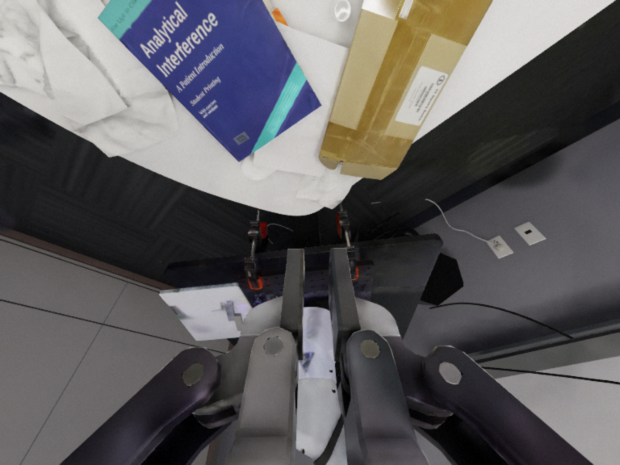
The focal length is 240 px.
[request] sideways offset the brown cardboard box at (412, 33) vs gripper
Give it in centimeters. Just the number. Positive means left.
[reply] -12.8
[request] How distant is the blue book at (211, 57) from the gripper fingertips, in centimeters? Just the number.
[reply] 36.6
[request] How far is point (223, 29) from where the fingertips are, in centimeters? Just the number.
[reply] 36.2
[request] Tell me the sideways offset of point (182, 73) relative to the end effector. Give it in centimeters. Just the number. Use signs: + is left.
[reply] +18.5
